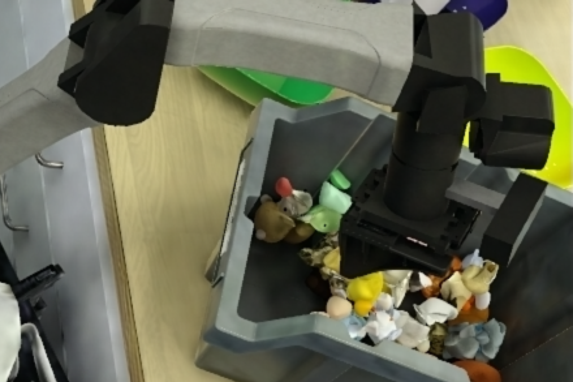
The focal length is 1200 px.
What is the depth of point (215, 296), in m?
1.062
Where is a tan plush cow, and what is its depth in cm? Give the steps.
Position in the image: (453, 287)
Opposite edges: (461, 310), (473, 264)
Size in the image = √((473 - 461)² + (310 - 264)²) = 48 px
True size ≈ 5.0 cm
Depth = focal length × true size / size in the image = 1200 × 5.0 / 48 = 125.0 cm
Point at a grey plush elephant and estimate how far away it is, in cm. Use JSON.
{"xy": [485, 343], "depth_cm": 120.3}
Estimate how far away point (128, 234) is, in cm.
119.0
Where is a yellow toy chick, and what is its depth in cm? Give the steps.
Position in the image: (366, 290)
Opposite edges: (362, 276), (367, 312)
Size in the image = √((367 - 362)² + (312 - 276)²) = 36 px
True size ≈ 3.3 cm
Depth = focal length × true size / size in the image = 1200 × 3.3 / 36 = 110.0 cm
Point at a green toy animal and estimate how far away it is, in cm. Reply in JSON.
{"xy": [330, 220], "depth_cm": 122.5}
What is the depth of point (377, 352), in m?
1.021
